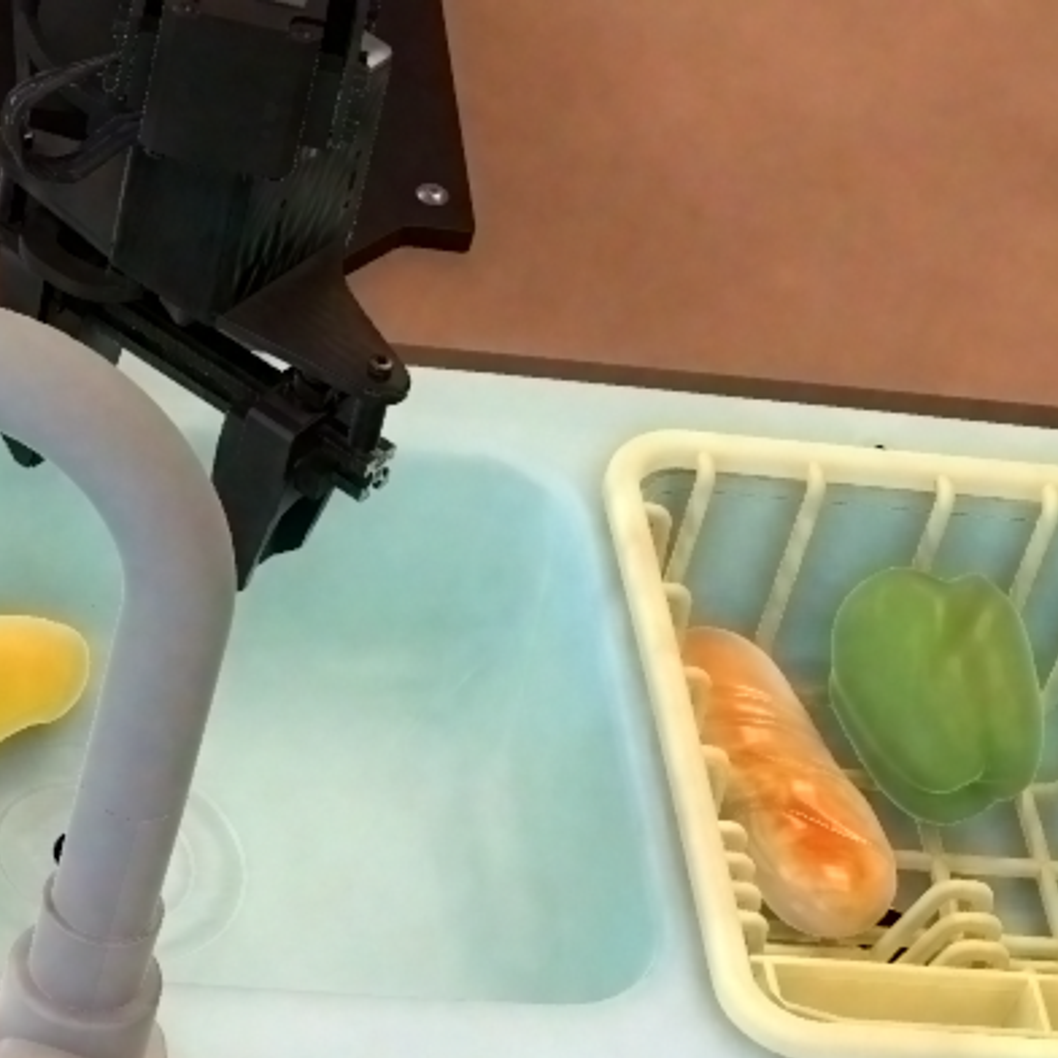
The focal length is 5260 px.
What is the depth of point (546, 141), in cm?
142.5
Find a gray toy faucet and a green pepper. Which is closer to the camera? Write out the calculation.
Gray toy faucet: at (66, 972), depth ≈ 93.8 cm
Green pepper: at (921, 732), depth ≈ 114.6 cm
Comparison: 93.8 < 114.6
Answer: gray toy faucet
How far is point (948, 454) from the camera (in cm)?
119.3
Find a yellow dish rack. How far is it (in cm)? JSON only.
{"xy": [959, 1010], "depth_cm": 108.1}
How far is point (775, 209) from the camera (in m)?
1.43
